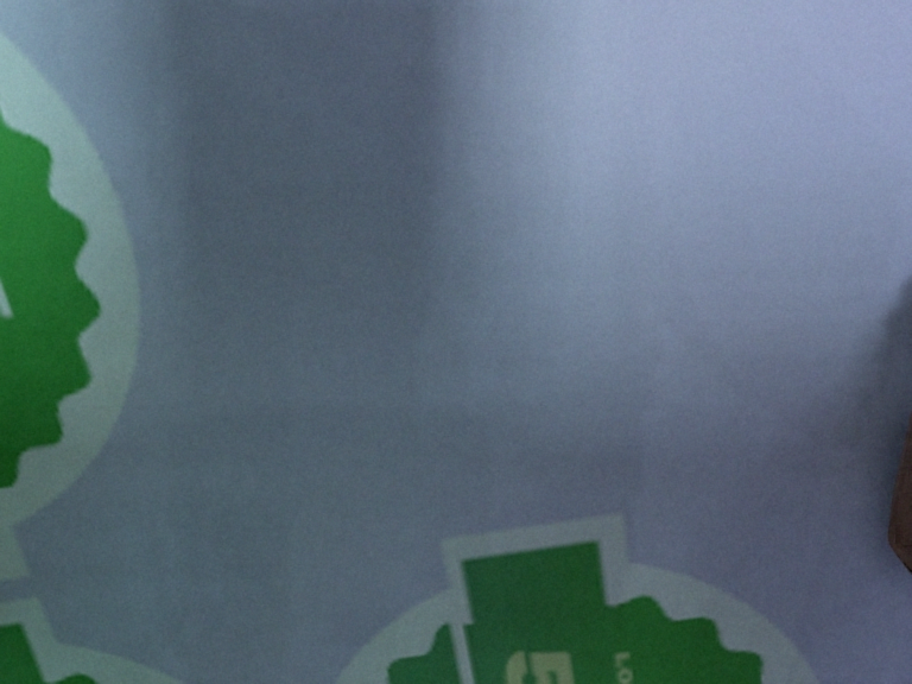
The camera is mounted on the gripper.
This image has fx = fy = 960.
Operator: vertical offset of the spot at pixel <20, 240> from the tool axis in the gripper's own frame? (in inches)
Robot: For the arm to point straight at the spot at pixel <20, 240>, its up/down shift in the gripper frame is 0.5 inches up.
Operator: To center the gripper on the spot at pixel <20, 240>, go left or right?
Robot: Should be left.
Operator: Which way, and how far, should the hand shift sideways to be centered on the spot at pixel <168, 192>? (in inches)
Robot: Roughly 0.7 inches left for the spot at pixel <168, 192>.
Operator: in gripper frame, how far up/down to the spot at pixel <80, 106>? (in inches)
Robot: In the end effector's frame, the vertical correction needed to align with the spot at pixel <80, 106> is 0.9 inches up.
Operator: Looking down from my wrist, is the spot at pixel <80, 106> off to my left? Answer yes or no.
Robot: Yes
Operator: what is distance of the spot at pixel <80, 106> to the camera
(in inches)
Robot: It's about 2.7 inches away.
